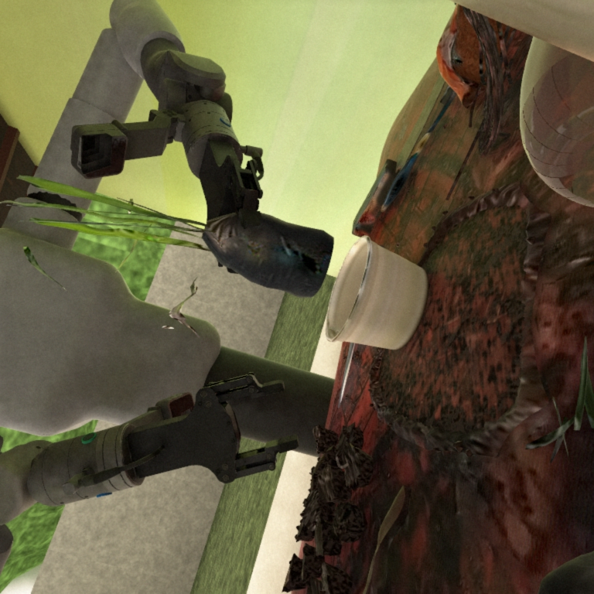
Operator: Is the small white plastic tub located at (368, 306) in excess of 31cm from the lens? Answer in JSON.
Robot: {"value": true}
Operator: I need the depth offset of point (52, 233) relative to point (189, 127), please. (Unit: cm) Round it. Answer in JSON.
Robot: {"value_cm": 22}
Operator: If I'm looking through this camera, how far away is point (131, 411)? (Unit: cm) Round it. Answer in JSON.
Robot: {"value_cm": 68}
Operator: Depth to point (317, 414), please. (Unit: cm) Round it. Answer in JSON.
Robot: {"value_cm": 74}
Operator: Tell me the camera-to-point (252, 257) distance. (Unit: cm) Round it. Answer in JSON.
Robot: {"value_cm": 39}
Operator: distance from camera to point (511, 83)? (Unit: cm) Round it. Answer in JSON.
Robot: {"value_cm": 39}
